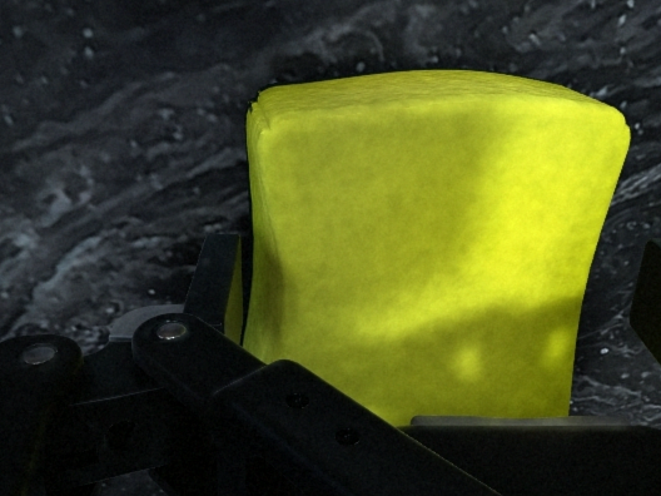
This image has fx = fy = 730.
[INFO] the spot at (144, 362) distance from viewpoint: 11 cm
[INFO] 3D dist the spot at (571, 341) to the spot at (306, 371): 9 cm
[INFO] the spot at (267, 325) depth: 16 cm
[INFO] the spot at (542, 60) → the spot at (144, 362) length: 11 cm
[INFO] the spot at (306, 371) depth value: 9 cm
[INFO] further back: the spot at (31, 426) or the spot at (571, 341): the spot at (571, 341)
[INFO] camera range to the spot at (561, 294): 16 cm
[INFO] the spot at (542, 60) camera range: 16 cm
